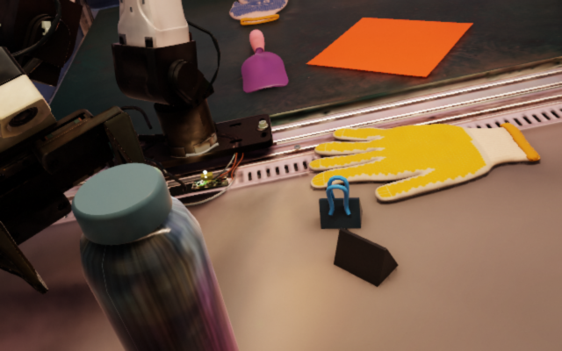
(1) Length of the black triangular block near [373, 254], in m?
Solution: 0.054
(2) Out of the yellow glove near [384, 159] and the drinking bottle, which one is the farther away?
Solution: yellow glove
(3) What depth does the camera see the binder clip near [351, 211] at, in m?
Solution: 0.545
